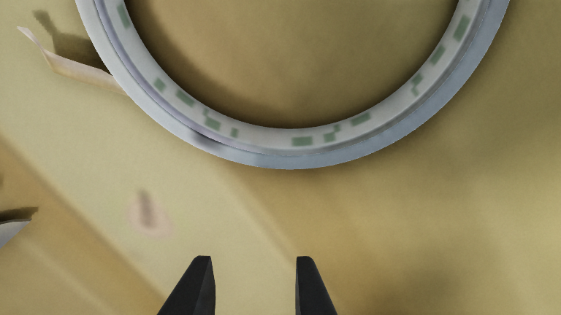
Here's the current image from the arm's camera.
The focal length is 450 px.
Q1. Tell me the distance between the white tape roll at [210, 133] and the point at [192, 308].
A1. roughly 1.8 in

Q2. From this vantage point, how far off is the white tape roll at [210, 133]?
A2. roughly 4.3 in

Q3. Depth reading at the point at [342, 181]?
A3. roughly 5.1 in

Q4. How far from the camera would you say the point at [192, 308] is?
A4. roughly 3.0 in

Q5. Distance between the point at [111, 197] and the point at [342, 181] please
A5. roughly 2.7 in

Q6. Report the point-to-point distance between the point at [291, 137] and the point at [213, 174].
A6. roughly 1.1 in

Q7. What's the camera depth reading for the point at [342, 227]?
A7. roughly 5.4 in

